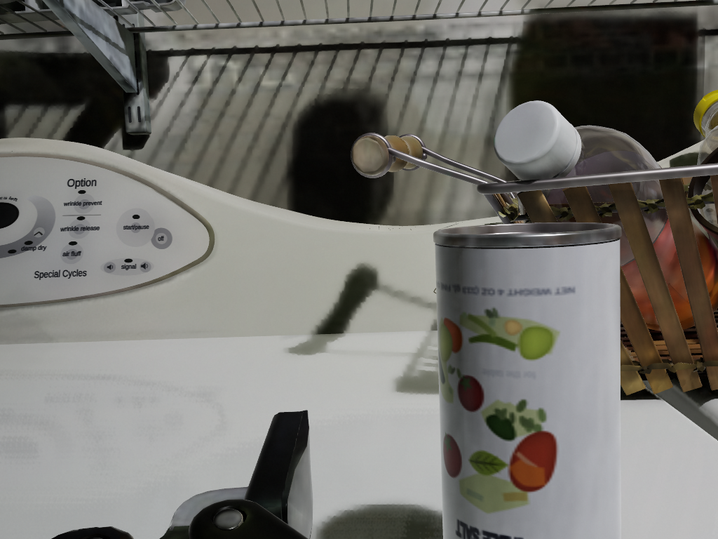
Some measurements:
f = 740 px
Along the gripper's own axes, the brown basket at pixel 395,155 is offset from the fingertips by 0.017 meters to the left, 0.039 meters up and 0.242 meters forward.
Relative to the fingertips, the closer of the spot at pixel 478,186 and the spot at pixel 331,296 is the spot at pixel 478,186.
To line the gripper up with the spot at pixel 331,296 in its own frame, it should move 0.059 meters to the left and 0.080 meters down.
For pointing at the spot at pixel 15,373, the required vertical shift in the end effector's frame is down.
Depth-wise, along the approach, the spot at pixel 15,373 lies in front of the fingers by 0.279 meters.
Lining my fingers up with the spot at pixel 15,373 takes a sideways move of 0.253 meters to the left.
